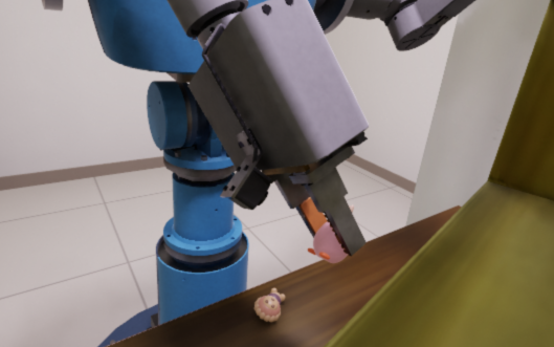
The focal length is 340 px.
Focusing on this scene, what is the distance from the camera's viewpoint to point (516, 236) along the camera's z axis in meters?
0.236

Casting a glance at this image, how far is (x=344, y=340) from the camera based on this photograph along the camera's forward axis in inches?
5.86

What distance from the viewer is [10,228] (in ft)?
5.677

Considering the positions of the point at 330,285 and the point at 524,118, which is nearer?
the point at 524,118

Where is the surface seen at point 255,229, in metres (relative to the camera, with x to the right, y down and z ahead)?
(-0.115, 0.297, 1.874)

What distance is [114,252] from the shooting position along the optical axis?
5.304 feet

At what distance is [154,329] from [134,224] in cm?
160.8

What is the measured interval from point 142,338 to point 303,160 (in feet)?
0.877

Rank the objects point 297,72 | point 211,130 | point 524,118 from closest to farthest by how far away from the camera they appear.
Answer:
point 297,72
point 524,118
point 211,130

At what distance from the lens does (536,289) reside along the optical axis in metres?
0.184

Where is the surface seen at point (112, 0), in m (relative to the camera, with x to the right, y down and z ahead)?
(-0.168, -0.178, 0.352)

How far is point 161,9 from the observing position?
1.175 ft

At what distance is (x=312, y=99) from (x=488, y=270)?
0.145 metres

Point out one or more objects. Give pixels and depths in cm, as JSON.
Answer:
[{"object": "small pink animal toy", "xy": [330, 253], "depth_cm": 24.3}, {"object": "lion toy", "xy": [271, 301], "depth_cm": 36.4}]

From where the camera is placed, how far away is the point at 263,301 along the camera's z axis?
0.366 meters

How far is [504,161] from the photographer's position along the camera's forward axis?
0.316 m

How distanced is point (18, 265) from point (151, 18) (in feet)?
5.163

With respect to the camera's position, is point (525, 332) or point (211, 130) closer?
point (525, 332)
